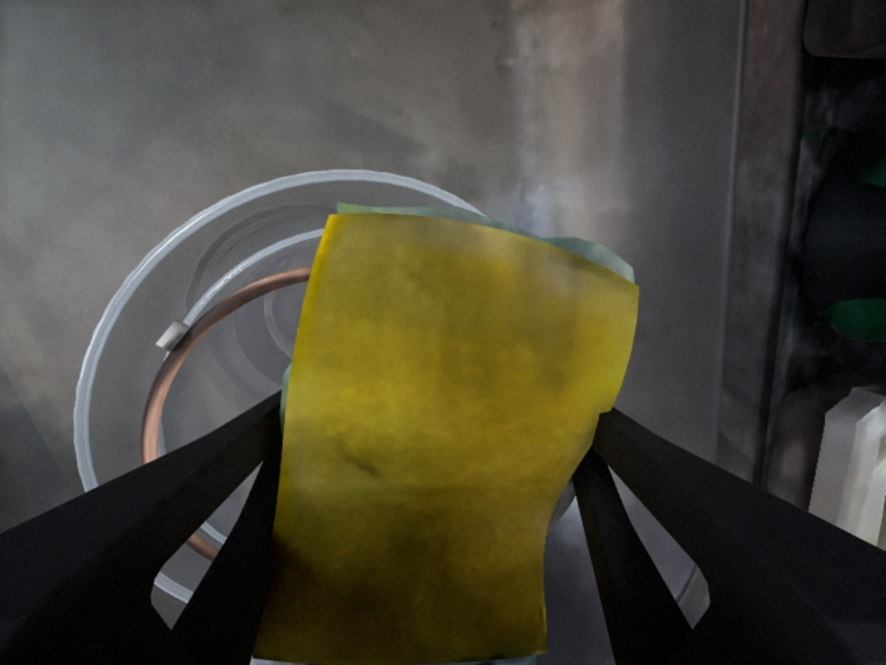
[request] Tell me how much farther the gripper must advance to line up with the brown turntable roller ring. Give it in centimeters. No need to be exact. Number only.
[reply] 5
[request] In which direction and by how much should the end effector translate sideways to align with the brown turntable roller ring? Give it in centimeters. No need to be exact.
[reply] 11 to the left
